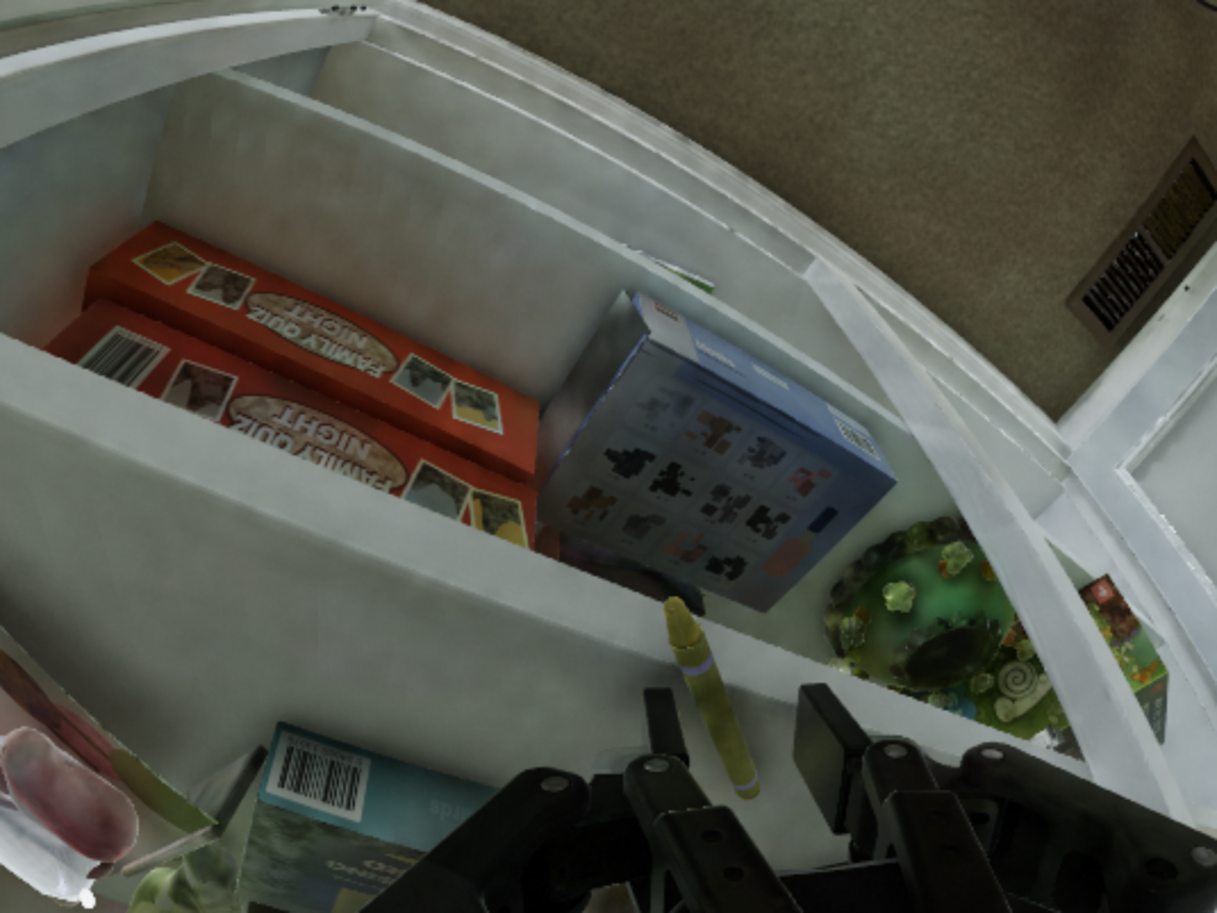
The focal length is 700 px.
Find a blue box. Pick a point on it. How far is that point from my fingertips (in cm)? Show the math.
Where the fingertips would meet: pixel (734, 722), depth ≈ 16.8 cm
Blue box: pixel (683, 483), depth ≈ 41.0 cm
Forward = object depth - fingertip depth = 41.0 - 16.8 = 24.2 cm
Right of the fingertips ≈ 1.6 cm
Down from the fingertips ≈ -7.9 cm
Straight-line distance = sqrt(forward^2 + right^2 + down^2) = sqrt(24.2^2 + 1.6^2 + (-7.9)^2) = 25.5 cm
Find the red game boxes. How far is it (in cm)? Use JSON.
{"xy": [358, 367], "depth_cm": 35.6}
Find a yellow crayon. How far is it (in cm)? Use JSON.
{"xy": [701, 668], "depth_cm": 15.3}
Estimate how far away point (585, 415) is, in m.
0.39
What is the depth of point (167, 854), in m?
0.18
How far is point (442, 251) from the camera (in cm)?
37.0
